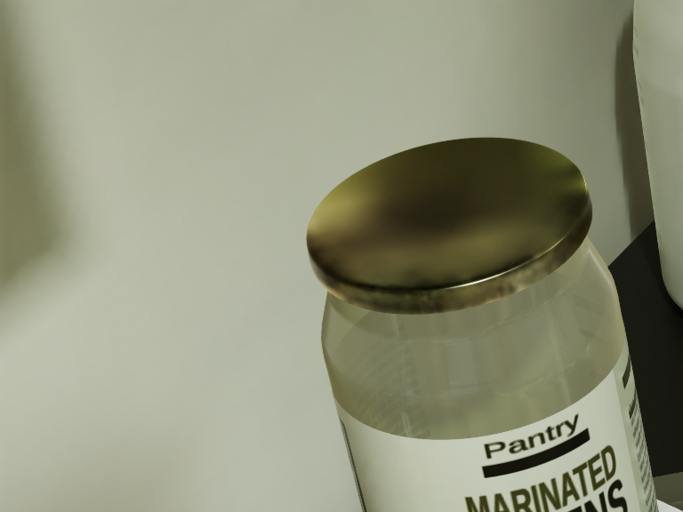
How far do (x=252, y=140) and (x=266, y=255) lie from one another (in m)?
0.069

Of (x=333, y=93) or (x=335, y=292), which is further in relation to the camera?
(x=333, y=93)

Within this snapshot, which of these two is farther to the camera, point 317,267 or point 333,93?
point 333,93

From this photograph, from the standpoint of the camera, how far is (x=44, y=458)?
1267 millimetres

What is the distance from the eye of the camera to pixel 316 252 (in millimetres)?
747

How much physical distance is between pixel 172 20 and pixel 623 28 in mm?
486

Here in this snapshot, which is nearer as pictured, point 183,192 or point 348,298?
point 348,298

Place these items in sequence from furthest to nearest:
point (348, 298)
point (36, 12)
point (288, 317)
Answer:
point (288, 317), point (36, 12), point (348, 298)

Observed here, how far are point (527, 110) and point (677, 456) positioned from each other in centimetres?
25.6

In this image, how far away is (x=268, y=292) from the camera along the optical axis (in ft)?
4.609

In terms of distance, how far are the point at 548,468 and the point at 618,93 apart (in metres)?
0.980

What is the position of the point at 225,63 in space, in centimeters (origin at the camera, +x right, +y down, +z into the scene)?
(-6.2, -10.3, 134.2)

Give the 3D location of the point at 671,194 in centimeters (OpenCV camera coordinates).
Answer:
(20.4, -3.8, 155.2)

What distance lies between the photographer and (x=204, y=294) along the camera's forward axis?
1357 millimetres

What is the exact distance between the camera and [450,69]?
5.007 ft

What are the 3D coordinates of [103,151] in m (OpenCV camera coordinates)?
(-0.120, -0.053, 1.270)

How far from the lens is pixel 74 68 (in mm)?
1242

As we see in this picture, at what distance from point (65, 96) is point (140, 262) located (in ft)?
0.365

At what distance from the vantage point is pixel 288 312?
4.672 feet

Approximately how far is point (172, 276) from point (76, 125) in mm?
119

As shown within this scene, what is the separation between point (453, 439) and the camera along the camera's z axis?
2.431ft

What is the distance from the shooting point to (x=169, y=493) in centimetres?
135.8

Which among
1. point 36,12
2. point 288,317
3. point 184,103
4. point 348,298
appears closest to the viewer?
point 348,298
